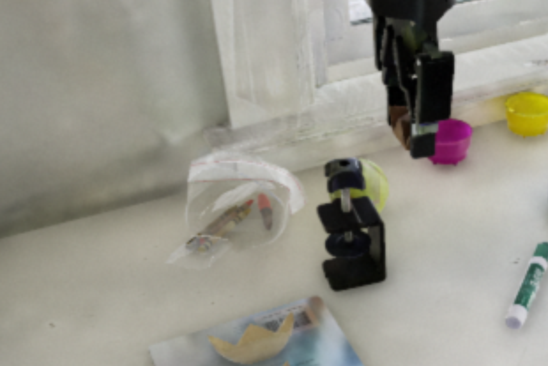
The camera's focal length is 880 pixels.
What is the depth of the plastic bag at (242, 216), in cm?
88.9
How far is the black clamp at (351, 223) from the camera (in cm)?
78.9
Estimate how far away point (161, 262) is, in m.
0.883
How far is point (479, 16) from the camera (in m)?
1.050
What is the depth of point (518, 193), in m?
0.946
